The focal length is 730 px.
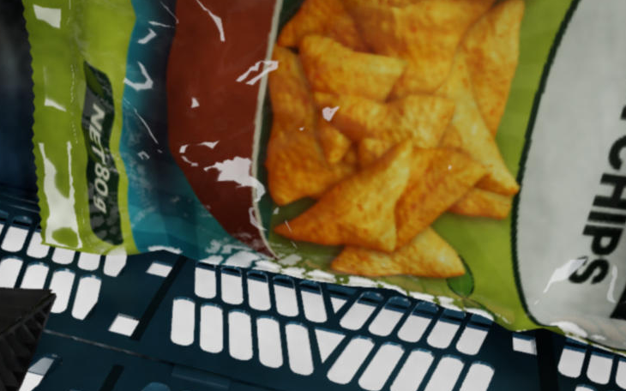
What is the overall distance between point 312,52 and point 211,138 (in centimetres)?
3.3

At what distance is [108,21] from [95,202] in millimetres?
59

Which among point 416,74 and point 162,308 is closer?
point 416,74

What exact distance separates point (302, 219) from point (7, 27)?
11.9cm

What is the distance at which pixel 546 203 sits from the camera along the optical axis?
0.170 m

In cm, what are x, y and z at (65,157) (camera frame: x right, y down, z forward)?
(-7.4, -1.1, 21.6)

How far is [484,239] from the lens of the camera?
0.582 ft

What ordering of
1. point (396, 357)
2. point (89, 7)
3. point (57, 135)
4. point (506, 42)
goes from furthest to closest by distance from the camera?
point (396, 357) > point (57, 135) > point (89, 7) > point (506, 42)

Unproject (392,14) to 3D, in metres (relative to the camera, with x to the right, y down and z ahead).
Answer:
(0.018, -0.041, 0.164)

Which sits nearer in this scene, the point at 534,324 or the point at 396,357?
the point at 534,324

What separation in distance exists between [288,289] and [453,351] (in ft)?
0.237

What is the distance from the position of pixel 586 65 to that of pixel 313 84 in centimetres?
6.1

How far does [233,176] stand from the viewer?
0.601 feet

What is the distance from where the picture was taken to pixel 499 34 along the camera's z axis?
0.530 feet

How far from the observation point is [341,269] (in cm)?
19.5

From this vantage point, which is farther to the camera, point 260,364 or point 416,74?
point 260,364

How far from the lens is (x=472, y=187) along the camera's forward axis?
0.572ft

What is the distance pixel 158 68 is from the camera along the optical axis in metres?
0.178

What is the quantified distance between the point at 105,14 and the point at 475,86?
3.71 inches

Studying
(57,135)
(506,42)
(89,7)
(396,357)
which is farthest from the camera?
(396,357)

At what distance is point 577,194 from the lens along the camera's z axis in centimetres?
16.8

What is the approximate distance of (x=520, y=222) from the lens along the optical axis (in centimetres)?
17.4

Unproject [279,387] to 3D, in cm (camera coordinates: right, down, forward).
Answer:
(-0.9, 5.2, 19.4)
